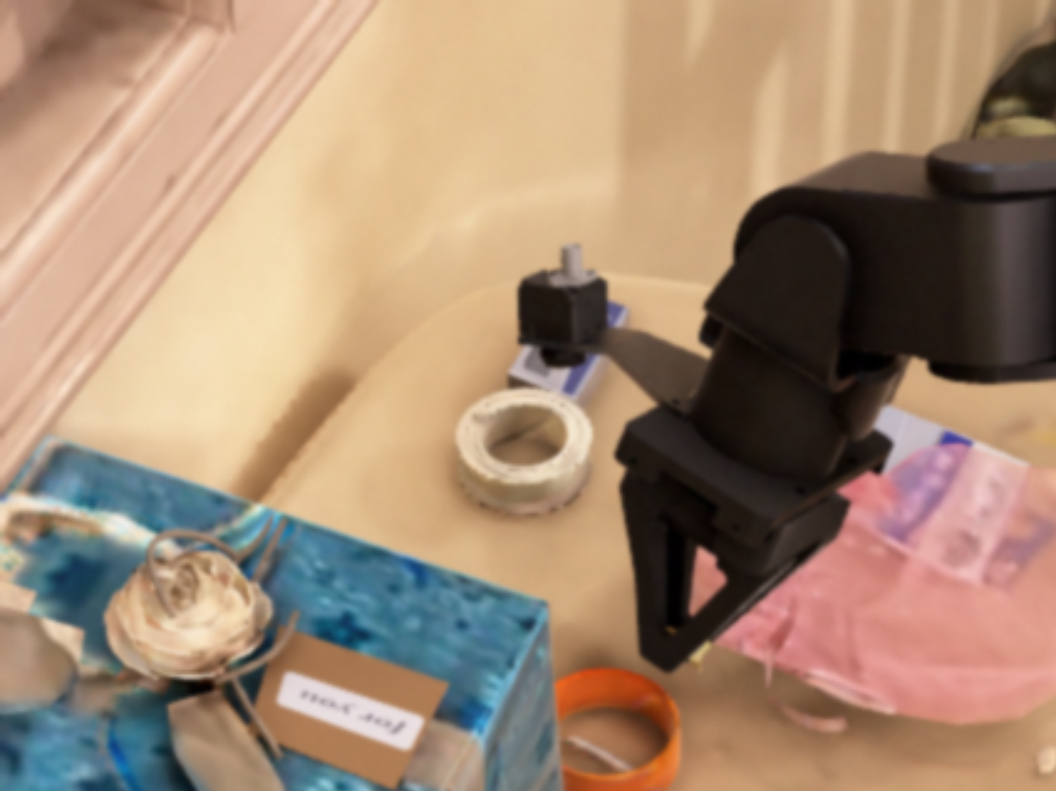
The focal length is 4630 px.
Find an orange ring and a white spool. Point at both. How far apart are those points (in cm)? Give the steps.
Orange ring: at (638, 779), depth ≈ 172.2 cm
White spool: at (534, 417), depth ≈ 186.4 cm
Offset in the image plane ≈ 14.3 cm
Depth offset = 186.4 - 172.2 = 14.2 cm
Distance = √(offset in the image plane² + depth offset²) = √(14.3² + 14.2²) = 20.2 cm
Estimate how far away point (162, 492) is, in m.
1.66
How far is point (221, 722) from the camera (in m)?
1.57
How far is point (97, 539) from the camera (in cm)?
164.4
